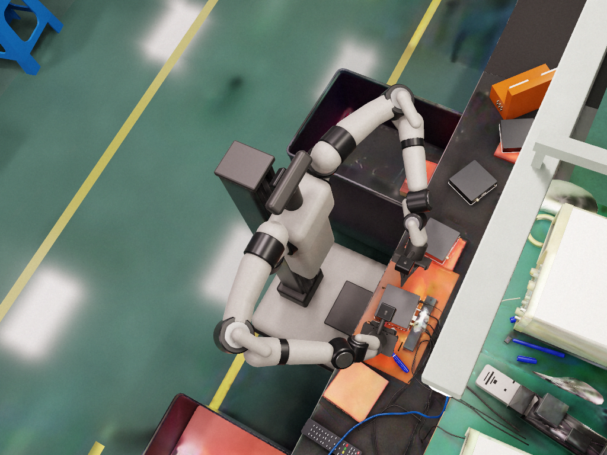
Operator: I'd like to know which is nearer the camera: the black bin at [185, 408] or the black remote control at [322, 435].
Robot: The black remote control
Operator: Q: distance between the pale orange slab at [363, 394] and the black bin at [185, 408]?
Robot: 0.82 meters
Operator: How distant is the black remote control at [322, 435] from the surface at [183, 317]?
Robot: 1.23 meters
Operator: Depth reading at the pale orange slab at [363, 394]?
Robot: 1.73 meters
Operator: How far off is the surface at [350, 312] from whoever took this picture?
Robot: 2.44 meters
